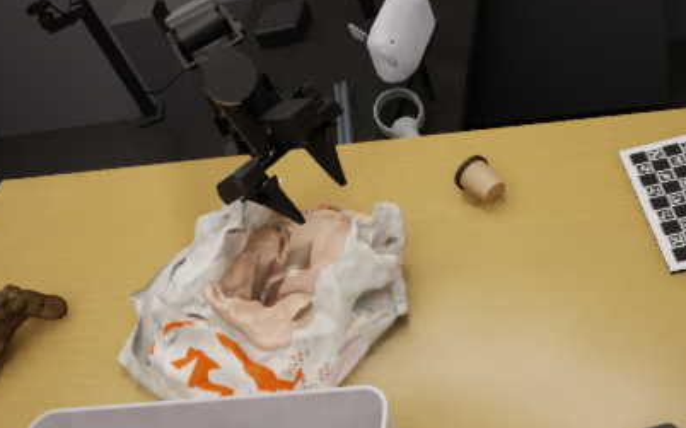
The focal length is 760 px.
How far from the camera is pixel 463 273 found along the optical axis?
3.131 ft

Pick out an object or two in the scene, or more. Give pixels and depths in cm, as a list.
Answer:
- controller (398,130): 138.3 cm

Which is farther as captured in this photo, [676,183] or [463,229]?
[463,229]

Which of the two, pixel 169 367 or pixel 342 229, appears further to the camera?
pixel 342 229

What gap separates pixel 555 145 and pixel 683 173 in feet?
0.588

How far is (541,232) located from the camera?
3.141 feet

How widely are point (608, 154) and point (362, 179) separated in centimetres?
35.3

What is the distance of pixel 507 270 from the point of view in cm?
93.4

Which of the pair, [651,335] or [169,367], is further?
[169,367]

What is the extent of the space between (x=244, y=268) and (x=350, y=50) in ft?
2.618

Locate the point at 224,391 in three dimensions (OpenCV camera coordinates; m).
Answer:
(-0.140, 0.209, 0.905)

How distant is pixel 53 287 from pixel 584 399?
0.832 meters

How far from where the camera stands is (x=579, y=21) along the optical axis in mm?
2255

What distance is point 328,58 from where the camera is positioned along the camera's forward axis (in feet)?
5.453

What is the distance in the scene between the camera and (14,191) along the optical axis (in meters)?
1.466

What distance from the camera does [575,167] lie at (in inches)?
39.97

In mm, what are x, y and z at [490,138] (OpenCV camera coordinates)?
(216, -110, 1114)

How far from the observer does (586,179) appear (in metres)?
0.994
